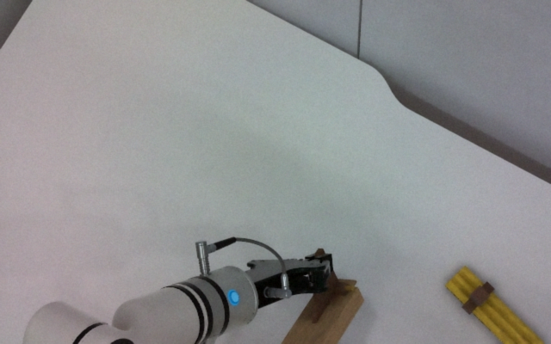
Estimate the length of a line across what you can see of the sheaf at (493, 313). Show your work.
Real size ≈ 3.1 cm
Edges: (483, 324), (504, 304)
Apparent size = √((504 − 483)² + (324 − 304)²) = 29 px
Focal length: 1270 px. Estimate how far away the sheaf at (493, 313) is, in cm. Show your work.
Distance = focal length × real size ÷ apparent size = 1270 × 3.1 ÷ 29 = 135.8 cm
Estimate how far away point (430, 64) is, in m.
1.367
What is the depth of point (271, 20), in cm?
147.7
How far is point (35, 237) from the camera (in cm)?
142.6
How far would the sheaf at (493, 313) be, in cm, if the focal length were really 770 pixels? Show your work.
Distance = focal length × real size ÷ apparent size = 770 × 3.1 ÷ 29 = 82.3 cm
